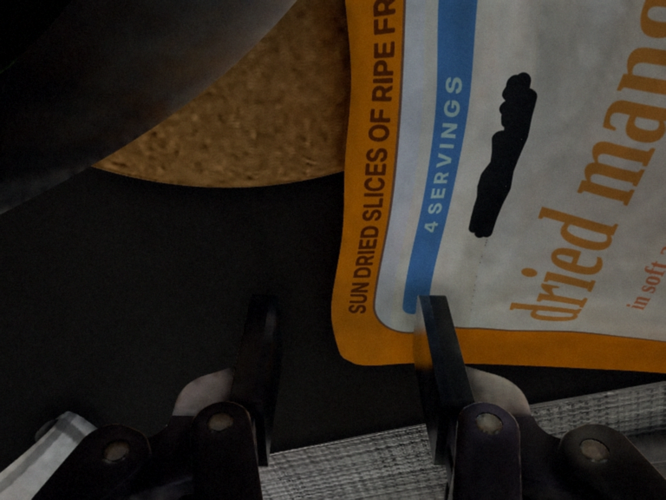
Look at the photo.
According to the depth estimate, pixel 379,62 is 4 in from the camera.
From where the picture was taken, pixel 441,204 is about 6 in away.
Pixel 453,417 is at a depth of 5 in.
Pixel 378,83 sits 5 in from the camera.
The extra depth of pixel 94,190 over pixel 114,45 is 5 in.
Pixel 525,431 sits 5 in from the camera.
